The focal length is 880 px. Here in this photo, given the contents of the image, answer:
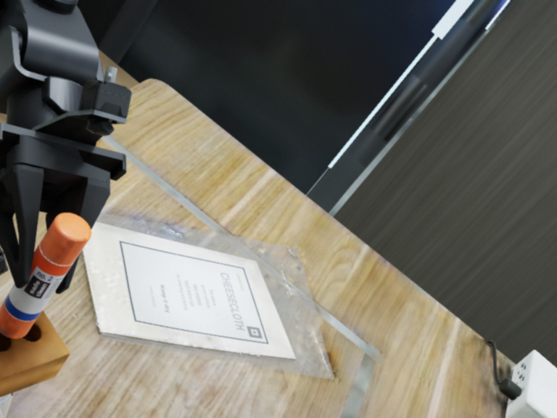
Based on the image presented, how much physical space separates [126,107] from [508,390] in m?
0.765

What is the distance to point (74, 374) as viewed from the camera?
79.0 cm

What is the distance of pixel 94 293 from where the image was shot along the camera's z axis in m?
0.872

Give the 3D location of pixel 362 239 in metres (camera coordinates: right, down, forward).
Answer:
(0.236, 0.085, 2.490)

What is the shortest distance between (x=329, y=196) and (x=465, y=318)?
529 mm

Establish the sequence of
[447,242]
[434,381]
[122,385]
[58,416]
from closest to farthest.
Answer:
1. [58,416]
2. [122,385]
3. [434,381]
4. [447,242]

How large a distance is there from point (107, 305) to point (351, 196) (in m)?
1.698

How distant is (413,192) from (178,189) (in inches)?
53.75

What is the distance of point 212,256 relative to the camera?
3.366 ft

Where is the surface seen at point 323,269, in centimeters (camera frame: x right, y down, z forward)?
(6.0, 8.0, 116.2)

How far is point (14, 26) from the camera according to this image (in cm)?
67.6

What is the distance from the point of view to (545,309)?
6.933ft

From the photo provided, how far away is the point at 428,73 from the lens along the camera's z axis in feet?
7.559

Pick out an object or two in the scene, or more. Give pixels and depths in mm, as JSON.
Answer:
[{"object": "orange glue stick", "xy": [48, 276], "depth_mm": 600}, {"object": "clear plastic bag", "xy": [267, 284], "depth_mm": 1061}]

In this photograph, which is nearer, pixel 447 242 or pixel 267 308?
pixel 267 308

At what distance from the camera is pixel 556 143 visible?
2.104m

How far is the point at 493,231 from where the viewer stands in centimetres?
221.2

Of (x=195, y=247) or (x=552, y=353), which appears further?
(x=552, y=353)
